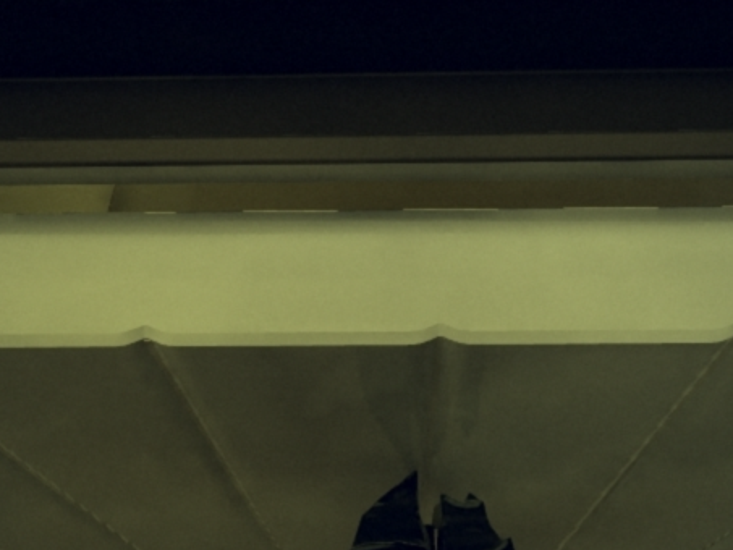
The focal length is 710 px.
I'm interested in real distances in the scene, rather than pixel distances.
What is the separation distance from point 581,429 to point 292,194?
12.1 centimetres

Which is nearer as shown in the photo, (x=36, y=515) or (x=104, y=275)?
(x=104, y=275)

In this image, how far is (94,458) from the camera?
0.10 m

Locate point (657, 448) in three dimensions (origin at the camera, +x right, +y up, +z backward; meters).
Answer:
(0.038, -0.022, -0.092)

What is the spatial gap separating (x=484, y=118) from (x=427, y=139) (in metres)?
0.01

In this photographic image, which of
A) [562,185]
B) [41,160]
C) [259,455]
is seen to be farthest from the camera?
[562,185]

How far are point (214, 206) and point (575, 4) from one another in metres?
0.13

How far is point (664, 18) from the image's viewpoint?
0.248 feet

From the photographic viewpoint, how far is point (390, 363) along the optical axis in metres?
0.07

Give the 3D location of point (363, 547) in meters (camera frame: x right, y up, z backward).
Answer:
(0.000, -0.031, -0.081)

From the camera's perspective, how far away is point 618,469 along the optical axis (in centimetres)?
9.8

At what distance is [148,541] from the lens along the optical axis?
0.440 feet

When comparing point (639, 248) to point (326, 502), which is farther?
point (326, 502)

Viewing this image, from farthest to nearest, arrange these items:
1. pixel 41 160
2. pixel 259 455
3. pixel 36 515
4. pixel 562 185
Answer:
pixel 562 185, pixel 36 515, pixel 259 455, pixel 41 160

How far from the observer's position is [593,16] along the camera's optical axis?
0.08 meters

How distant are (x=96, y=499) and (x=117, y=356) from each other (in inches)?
2.05

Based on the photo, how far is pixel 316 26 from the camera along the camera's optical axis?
0.08m

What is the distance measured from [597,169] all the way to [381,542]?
0.157ft

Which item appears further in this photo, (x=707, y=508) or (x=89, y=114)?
(x=707, y=508)

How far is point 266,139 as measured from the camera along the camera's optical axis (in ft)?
0.22

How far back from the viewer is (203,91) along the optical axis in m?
0.08

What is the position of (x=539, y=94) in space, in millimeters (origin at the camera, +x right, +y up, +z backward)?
(20, 21, -80)

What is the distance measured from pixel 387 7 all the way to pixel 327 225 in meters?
0.02
